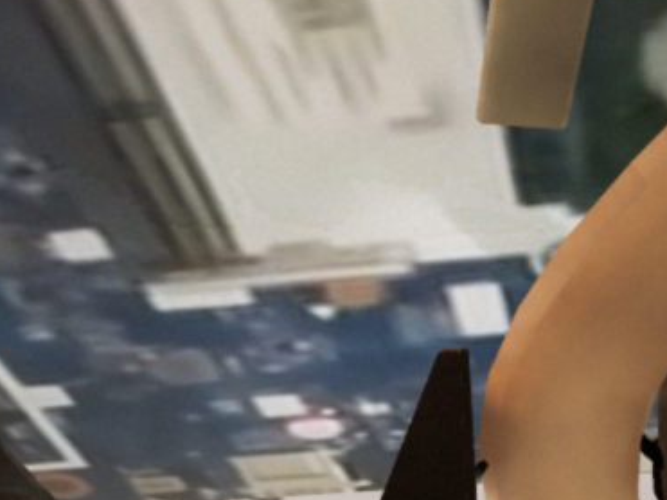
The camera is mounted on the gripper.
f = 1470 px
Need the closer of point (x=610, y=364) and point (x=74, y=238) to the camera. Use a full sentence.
For point (x=610, y=364) versus point (x=74, y=238), closer to the camera is point (x=610, y=364).
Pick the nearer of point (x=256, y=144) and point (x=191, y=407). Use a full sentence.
When point (x=256, y=144) and point (x=191, y=407) are compared by distance to the camera, the closer is point (x=256, y=144).
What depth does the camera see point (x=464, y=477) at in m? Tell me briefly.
The image puts point (x=464, y=477) at a depth of 0.067 meters.
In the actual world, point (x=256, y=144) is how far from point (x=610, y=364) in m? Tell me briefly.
distance from point (x=256, y=144) to point (x=610, y=364) is roughly 0.064 meters
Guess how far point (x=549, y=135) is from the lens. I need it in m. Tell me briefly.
Measured from the camera, point (x=549, y=135) is 0.123 meters away.
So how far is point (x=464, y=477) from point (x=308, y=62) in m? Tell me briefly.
The distance separating point (x=464, y=477) and point (x=308, y=62) is roughly 0.056 meters.
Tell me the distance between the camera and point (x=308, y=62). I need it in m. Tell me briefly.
Point (x=308, y=62) is at a depth of 0.116 meters.
